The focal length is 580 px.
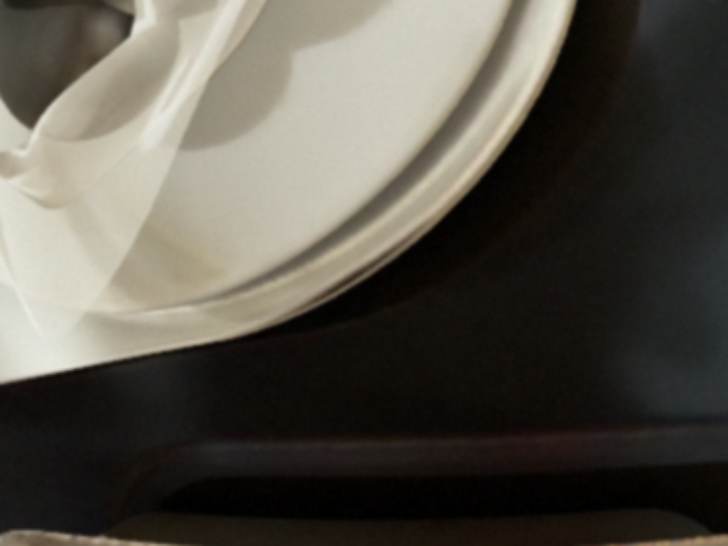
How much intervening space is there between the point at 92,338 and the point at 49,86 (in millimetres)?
64

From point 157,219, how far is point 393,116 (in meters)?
0.043

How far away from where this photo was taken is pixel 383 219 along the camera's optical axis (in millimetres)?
98

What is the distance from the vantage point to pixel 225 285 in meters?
0.097

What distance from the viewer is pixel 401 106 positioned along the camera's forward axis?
3.34 inches

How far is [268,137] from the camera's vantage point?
9.0cm

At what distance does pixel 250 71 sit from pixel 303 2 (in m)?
0.013

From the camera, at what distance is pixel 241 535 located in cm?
12.7

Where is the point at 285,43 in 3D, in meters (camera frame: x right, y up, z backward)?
(-0.013, 0.036, -0.086)

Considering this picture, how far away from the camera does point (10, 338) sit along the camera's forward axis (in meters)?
0.119

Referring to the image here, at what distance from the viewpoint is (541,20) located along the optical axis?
0.278 feet

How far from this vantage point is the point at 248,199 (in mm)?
93

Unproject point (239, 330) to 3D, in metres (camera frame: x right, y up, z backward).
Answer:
(-0.024, -0.010, -0.108)

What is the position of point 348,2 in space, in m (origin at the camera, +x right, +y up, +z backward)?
(-0.004, 0.041, -0.082)

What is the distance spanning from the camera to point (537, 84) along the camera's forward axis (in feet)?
0.292
